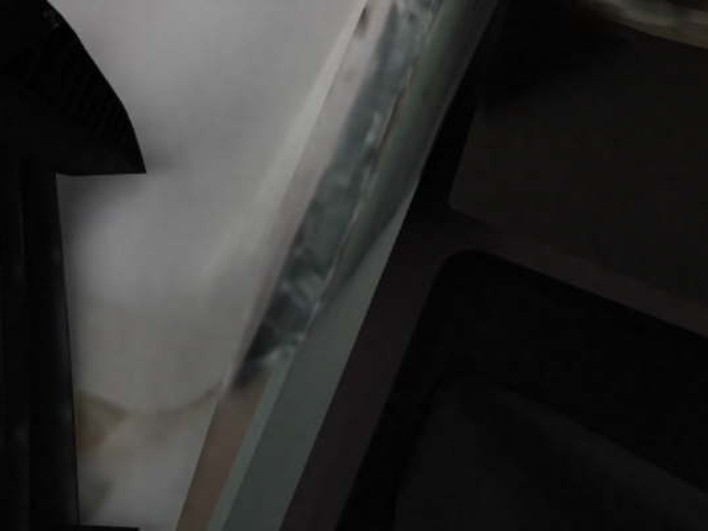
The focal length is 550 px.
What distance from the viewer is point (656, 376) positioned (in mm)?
609

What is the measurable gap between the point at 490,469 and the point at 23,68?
226 millimetres

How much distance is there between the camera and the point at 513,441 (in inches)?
9.94

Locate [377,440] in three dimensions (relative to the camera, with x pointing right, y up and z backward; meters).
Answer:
(0.029, -0.209, -0.653)

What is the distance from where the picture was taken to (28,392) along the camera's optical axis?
5.97 inches

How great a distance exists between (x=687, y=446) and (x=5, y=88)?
700 mm

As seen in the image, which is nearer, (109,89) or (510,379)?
(109,89)

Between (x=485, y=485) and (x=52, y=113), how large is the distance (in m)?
0.21

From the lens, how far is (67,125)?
128 mm

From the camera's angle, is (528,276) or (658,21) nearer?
(658,21)

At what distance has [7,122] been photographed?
0.13 m

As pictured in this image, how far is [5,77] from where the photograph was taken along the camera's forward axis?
4.31 inches

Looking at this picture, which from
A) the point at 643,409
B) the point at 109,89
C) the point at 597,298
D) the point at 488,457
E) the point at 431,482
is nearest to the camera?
the point at 109,89

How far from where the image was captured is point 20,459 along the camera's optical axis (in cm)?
14.8

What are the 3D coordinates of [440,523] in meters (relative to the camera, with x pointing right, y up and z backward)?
(0.049, -0.145, -0.306)

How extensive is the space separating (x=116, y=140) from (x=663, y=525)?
0.17 m

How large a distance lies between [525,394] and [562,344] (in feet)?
0.24

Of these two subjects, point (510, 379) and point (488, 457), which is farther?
point (510, 379)

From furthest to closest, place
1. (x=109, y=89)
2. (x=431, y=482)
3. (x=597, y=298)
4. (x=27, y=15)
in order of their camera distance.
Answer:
(x=597, y=298), (x=431, y=482), (x=109, y=89), (x=27, y=15)

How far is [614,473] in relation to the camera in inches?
7.45

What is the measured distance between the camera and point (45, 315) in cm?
15.7

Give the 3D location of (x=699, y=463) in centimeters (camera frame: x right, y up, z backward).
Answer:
(38.6, -22.2, -59.4)

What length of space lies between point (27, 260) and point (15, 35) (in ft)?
0.21
